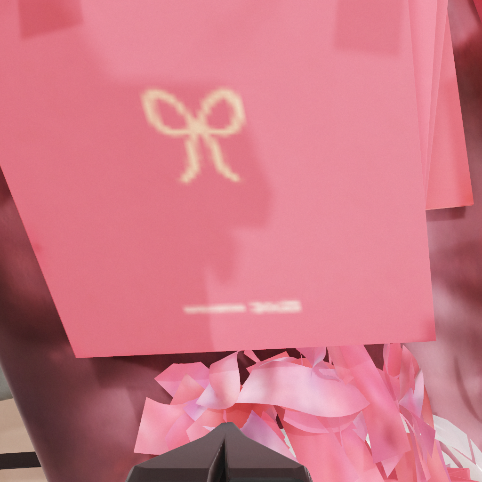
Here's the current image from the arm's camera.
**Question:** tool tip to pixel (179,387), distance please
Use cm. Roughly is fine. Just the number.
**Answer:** 3

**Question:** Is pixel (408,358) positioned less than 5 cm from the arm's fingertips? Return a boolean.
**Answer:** false

